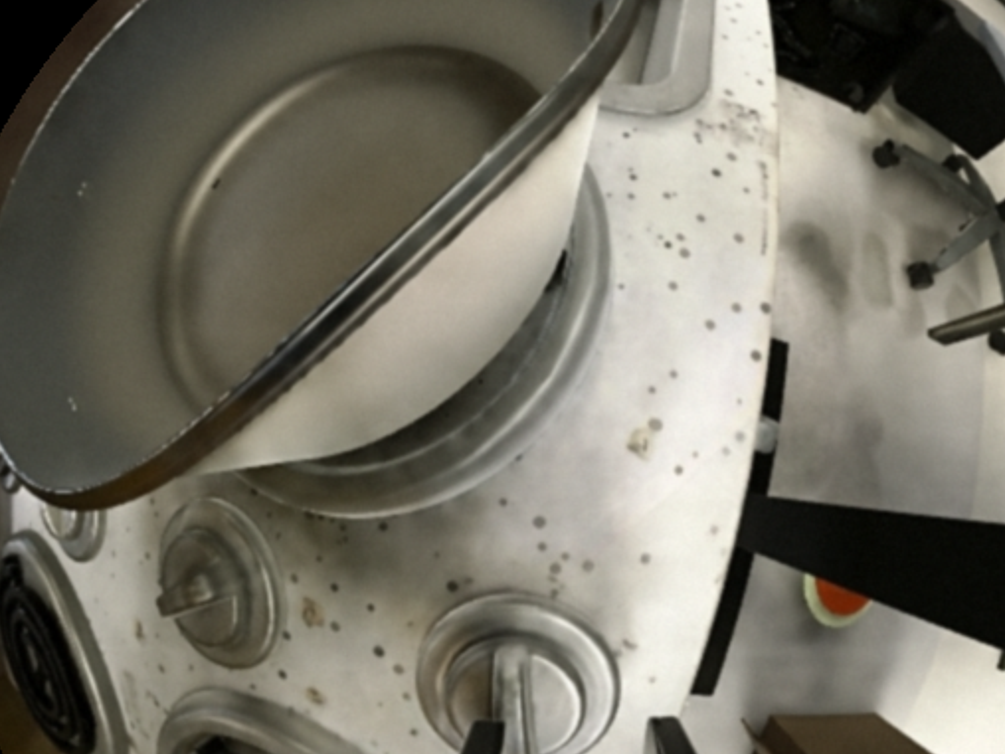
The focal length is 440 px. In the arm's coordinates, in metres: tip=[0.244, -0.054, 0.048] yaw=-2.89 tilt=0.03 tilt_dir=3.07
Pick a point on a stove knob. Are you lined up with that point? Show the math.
Stove knob: at (552, 703)
Going straight down, the gripper lands at: (574, 717)
Gap right in the picture ≈ -0.005 m
Gap up in the picture ≈ 0.004 m
Picture right, in the arm's axes = (cos(yaw), sin(yaw)) = (cos(-2.89), sin(-2.89)) = (-0.969, -0.249)
Picture up, in the arm's axes = (-sin(yaw), cos(yaw)) = (0.249, -0.969)
Move = gap right * picture right + gap up * picture up = -0.005 * (-0.969, -0.249) + 0.004 * (0.249, -0.969) = (0.006, -0.003) m
New position = tip + move = (0.244, -0.054) + (0.006, -0.003) = (0.250, -0.057) m
Length of the move = sqrt(0.006^2 + (-0.003)^2) = 0.007 m
Lined up (within 0.02 m)? 0.007 < 0.02, so yes
